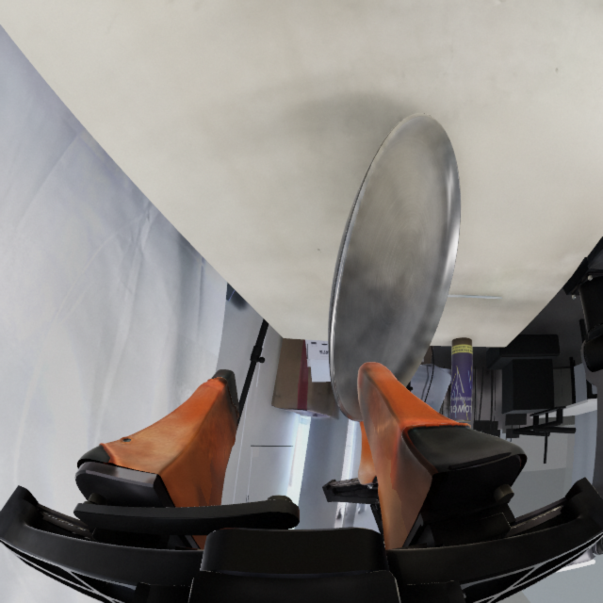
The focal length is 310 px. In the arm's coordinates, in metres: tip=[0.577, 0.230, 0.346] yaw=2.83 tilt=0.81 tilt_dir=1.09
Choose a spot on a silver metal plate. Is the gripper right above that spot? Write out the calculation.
Silver metal plate: pixel (413, 181)
Going straight down, the gripper lands at: (345, 77)
Offset right in the image ≈ 0.064 m
Offset up in the image ≈ -0.041 m
Image right, in the arm's axes = (cos(yaw), sin(yaw)) = (cos(2.83), sin(2.83)) = (-0.952, 0.307)
Image up, in the arm's axes = (-sin(yaw), cos(yaw)) = (-0.307, -0.952)
Move = offset right * image right + offset up * image up = 0.064 * (-0.952, 0.307) + (-0.041) * (-0.307, -0.952) = (-0.048, 0.059) m
New position = tip + move = (0.577, 0.230) + (-0.048, 0.059) = (0.529, 0.289) m
Distance to move = sqrt((-0.048)^2 + 0.059^2) = 0.076 m
Lined up (within 0.02 m)? 0.076 >= 0.02, so no
